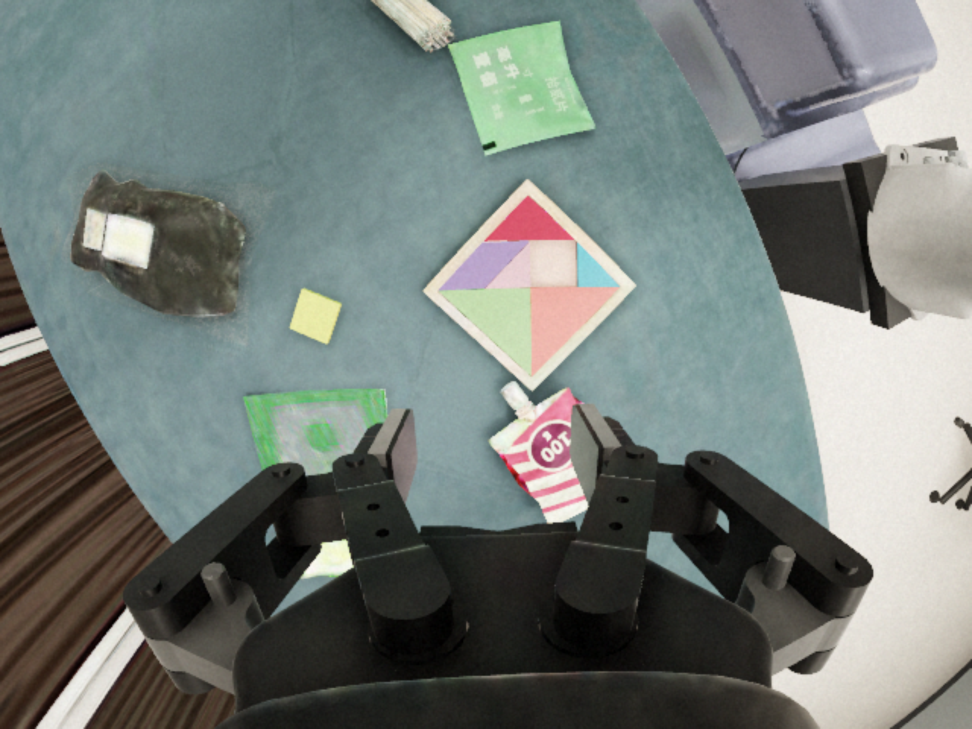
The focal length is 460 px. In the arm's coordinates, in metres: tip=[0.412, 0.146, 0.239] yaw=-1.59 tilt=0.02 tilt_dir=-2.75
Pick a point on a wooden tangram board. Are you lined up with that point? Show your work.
Wooden tangram board: at (559, 272)
Where the gripper would land: (486, 321)
Error right in the image ~ 0.057 m
Error up in the image ~ 0.036 m
Image right, in the arm's axes = (cos(yaw), sin(yaw)) = (cos(-1.59), sin(-1.59)) = (-0.019, -1.000)
Image up, in the arm's axes = (-sin(yaw), cos(yaw)) = (1.000, -0.019)
Move = error right * image right + error up * image up = 0.057 * (-0.019, -1.000) + 0.036 * (1.000, -0.019) = (0.035, -0.058) m
Goal = tip + move = (0.412, 0.146) + (0.035, -0.058) = (0.447, 0.088) m
Distance to move = sqrt(0.035**2 + (-0.058)**2) = 0.068 m
Lined up (within 0.02 m)? 0.068 >= 0.02, so no
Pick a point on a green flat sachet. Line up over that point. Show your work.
Green flat sachet: at (512, 76)
Where the gripper would land: (486, 321)
Error right in the image ~ 0.025 m
Error up in the image ~ 0.191 m
Image right, in the arm's axes = (cos(yaw), sin(yaw)) = (cos(-1.59), sin(-1.59)) = (-0.019, -1.000)
Image up, in the arm's axes = (-sin(yaw), cos(yaw)) = (1.000, -0.019)
Move = error right * image right + error up * image up = 0.025 * (-0.019, -1.000) + 0.191 * (1.000, -0.019) = (0.191, -0.029) m
Goal = tip + move = (0.412, 0.146) + (0.191, -0.029) = (0.603, 0.117) m
Distance to move = sqrt(0.191**2 + (-0.029)**2) = 0.193 m
Lined up before moving (within 0.02 m)? 0.193 >= 0.02, so no
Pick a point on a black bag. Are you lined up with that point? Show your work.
Black bag: at (140, 266)
Where the gripper would land: (486, 321)
Error right in the image ~ -0.297 m
Error up in the image ~ 0.068 m
Image right, in the arm's axes = (cos(yaw), sin(yaw)) = (cos(-1.59), sin(-1.59)) = (-0.019, -1.000)
Image up, in the arm's axes = (-sin(yaw), cos(yaw)) = (1.000, -0.019)
Move = error right * image right + error up * image up = -0.297 * (-0.019, -1.000) + 0.068 * (1.000, -0.019) = (0.074, 0.296) m
Goal = tip + move = (0.412, 0.146) + (0.074, 0.296) = (0.486, 0.442) m
Distance to move = sqrt(0.074**2 + 0.296**2) = 0.305 m
Lined up (within 0.02 m)? 0.305 >= 0.02, so no
